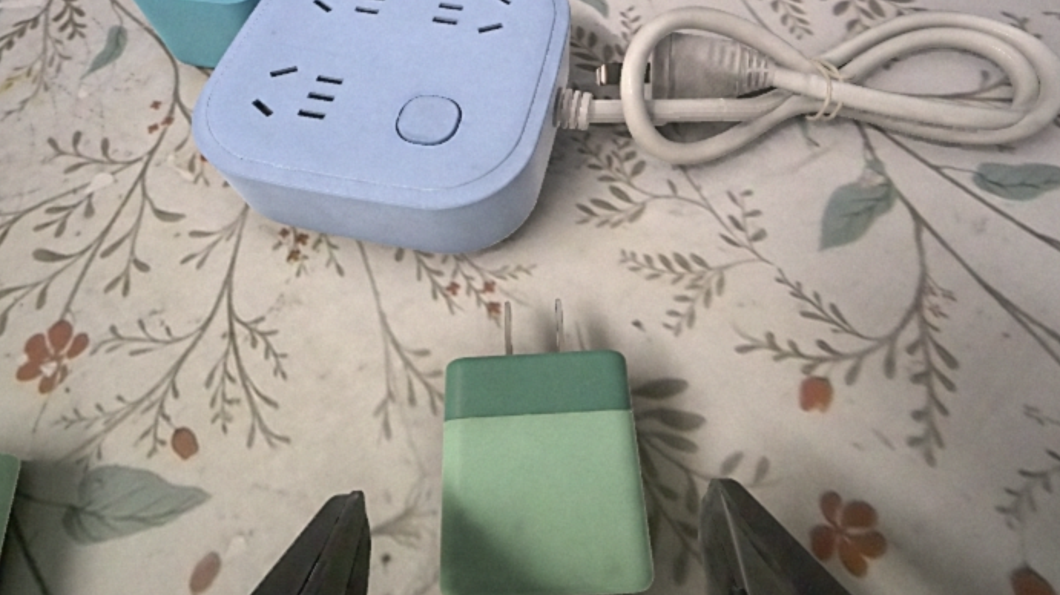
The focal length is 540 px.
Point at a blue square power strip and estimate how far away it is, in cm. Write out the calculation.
Pixel: (462, 51)
Edges: (217, 64), (587, 125)
Apparent size = √((587 − 217)² + (125 − 64)²) = 375 px
True size ≈ 10.9 cm
Distance = focal length × true size / apparent size = 540 × 10.9 / 375 = 15.7 cm
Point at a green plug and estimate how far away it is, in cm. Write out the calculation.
Pixel: (548, 463)
Edges: (443, 454), (636, 443)
Apparent size = √((636 − 443)² + (454 − 443)²) = 193 px
True size ≈ 3.9 cm
Distance = focal length × true size / apparent size = 540 × 3.9 / 193 = 10.9 cm
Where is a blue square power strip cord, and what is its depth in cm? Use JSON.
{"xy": [714, 106], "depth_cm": 16.0}
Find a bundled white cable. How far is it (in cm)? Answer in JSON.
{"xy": [680, 65], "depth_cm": 16.5}
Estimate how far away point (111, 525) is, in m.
0.127
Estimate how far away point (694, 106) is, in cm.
15.9
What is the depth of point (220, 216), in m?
0.167
